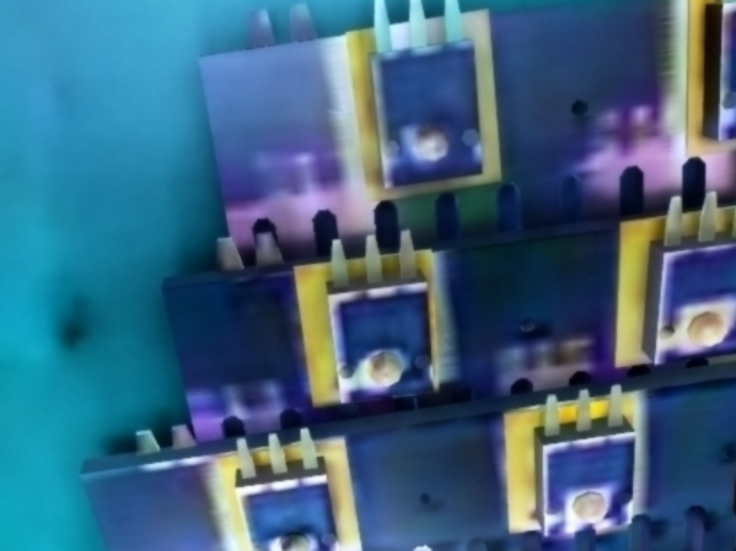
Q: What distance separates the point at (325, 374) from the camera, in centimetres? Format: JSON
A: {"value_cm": 13}
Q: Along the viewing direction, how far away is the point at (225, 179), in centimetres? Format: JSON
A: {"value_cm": 12}
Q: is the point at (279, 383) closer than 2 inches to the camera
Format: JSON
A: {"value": false}
